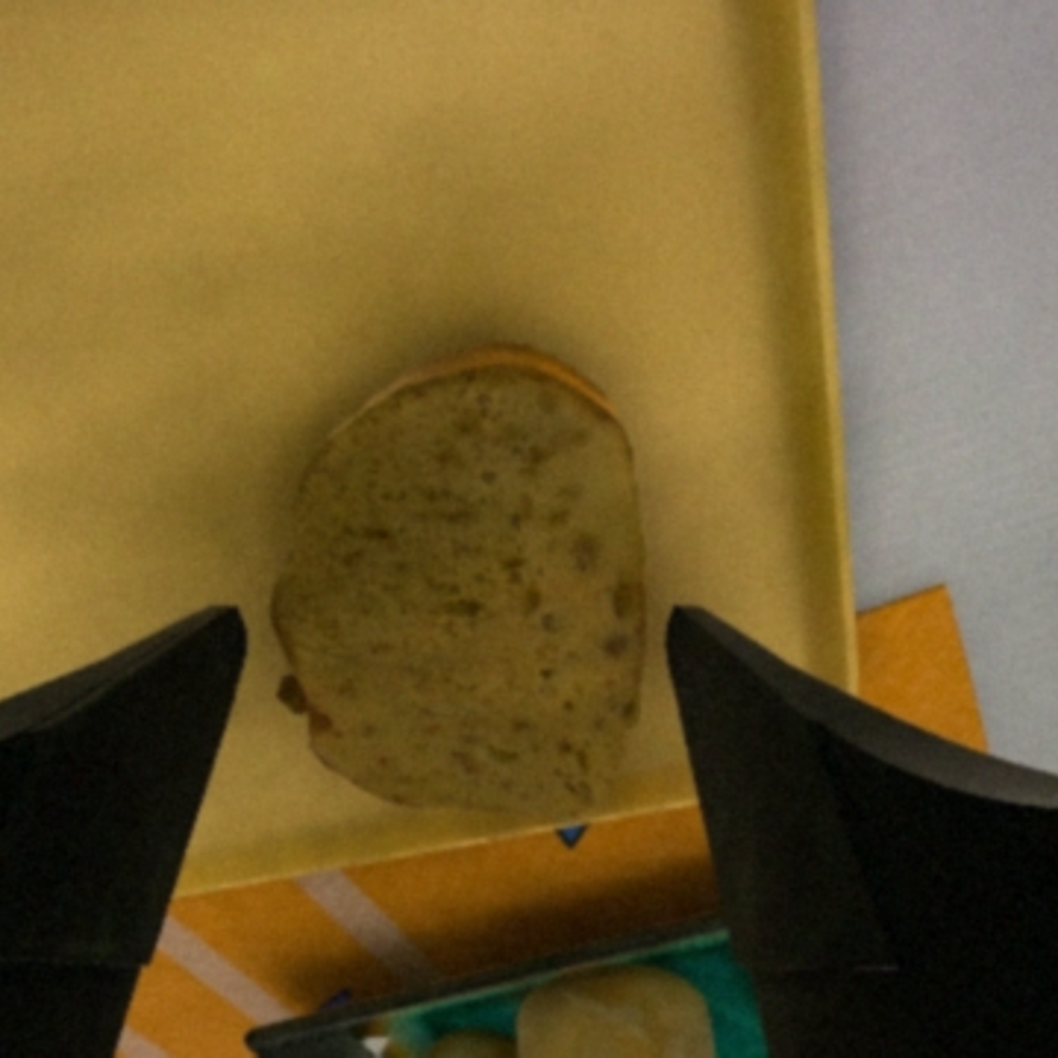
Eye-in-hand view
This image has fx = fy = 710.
<question>Measured side to side, is the brown bread slice at x=386, y=615 larger than 3 centimeters? (yes/no)</question>
<answer>Yes</answer>
<question>how far away is the brown bread slice at x=386, y=615 from the camera in this shot</question>
<answer>14.7 centimeters from the camera.</answer>
